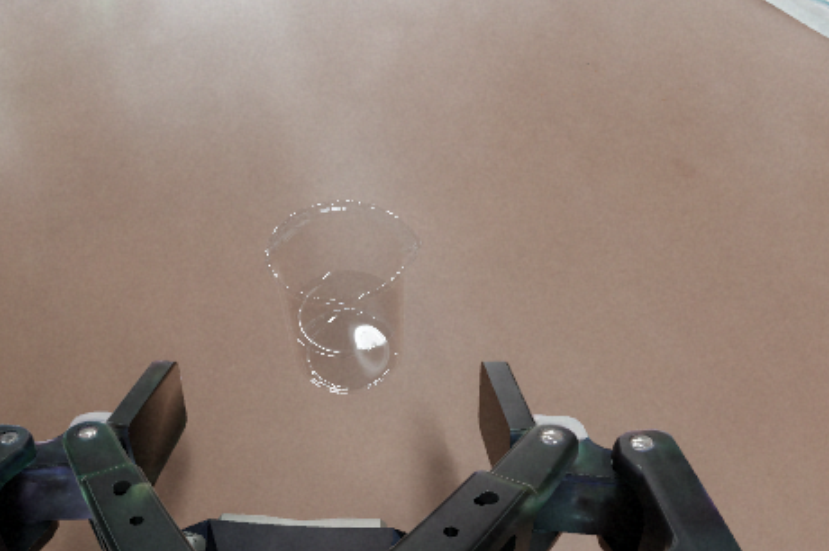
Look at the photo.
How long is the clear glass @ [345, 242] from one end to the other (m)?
0.071 metres
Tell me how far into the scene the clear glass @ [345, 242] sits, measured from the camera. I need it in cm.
20.8 centimetres
